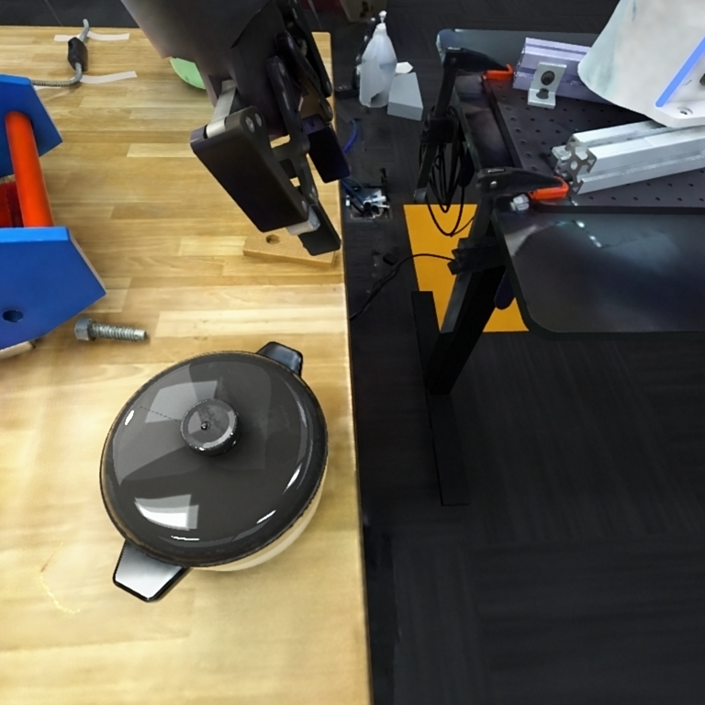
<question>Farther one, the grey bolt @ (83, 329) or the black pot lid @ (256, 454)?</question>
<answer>the grey bolt</answer>
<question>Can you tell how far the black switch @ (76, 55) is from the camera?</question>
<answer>57 cm</answer>
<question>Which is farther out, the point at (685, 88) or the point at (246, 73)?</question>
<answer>the point at (685, 88)</answer>
